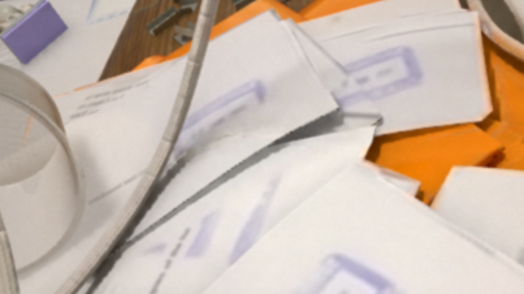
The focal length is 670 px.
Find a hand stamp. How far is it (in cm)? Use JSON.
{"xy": [35, 34], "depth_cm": 51.3}
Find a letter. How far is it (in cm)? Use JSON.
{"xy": [406, 82], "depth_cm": 25.6}
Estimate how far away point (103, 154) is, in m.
0.285
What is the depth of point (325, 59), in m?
0.280
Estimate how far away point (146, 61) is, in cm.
38.3
